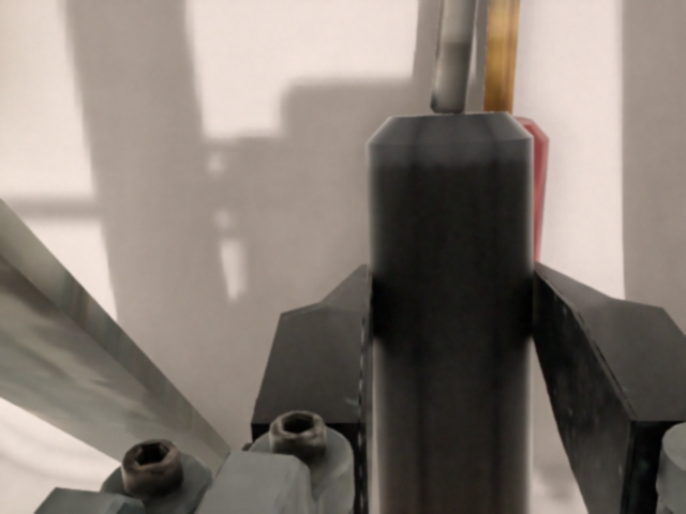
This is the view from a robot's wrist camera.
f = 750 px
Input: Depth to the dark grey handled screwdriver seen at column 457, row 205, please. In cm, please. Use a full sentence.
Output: The distance between the lens and the dark grey handled screwdriver seen at column 457, row 205 is 11.3 centimeters.
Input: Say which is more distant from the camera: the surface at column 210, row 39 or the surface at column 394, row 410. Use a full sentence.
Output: Between the surface at column 210, row 39 and the surface at column 394, row 410, the object deeper in the scene is the surface at column 210, row 39.
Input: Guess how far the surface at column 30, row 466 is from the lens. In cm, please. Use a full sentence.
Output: The range from the camera to the surface at column 30, row 466 is 19.7 centimeters.
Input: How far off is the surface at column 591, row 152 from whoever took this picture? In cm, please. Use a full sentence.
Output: The range from the camera to the surface at column 591, row 152 is 16.1 centimeters.
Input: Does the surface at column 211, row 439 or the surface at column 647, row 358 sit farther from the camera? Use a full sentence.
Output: Between the surface at column 211, row 439 and the surface at column 647, row 358, the object deeper in the scene is the surface at column 211, row 439.
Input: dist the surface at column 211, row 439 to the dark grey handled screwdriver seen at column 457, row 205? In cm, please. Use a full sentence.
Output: From the surface at column 211, row 439 to the dark grey handled screwdriver seen at column 457, row 205 it is 6.4 centimeters.
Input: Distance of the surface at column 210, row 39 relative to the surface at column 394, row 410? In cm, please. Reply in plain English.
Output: Straight-line distance, the surface at column 394, row 410 to the surface at column 210, row 39: 8.9 centimeters.
